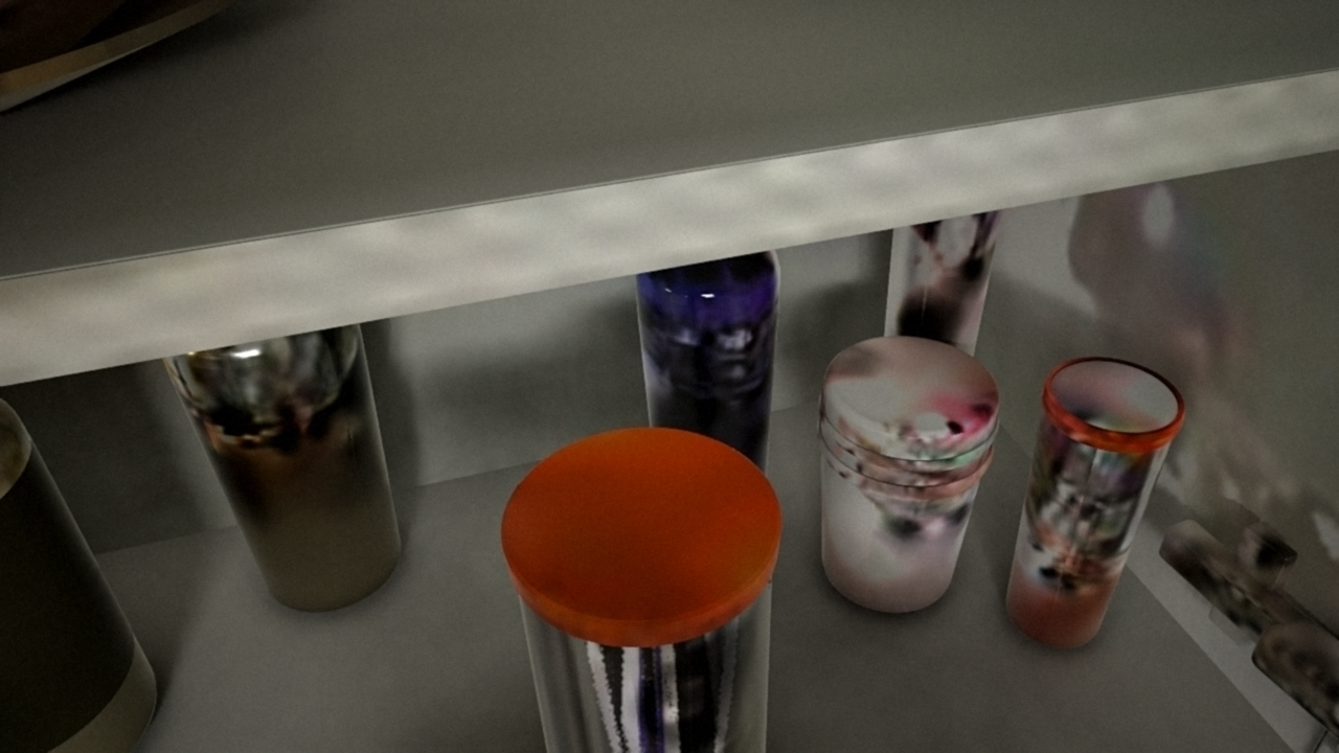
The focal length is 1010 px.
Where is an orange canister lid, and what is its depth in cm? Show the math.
Pixel: (700, 503)
Edges: (501, 537), (780, 537)
Size in pixels = 780 - 501 = 279 px
Physical size ≈ 7.4 cm
Distance from the camera = focal length × physical size / size in pixels = 1010 × 7.4 / 279 = 26.8 cm
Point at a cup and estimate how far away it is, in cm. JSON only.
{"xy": [917, 482], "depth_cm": 36.4}
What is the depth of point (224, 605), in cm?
43.2
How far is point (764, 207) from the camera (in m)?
0.178
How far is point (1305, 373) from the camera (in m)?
0.323
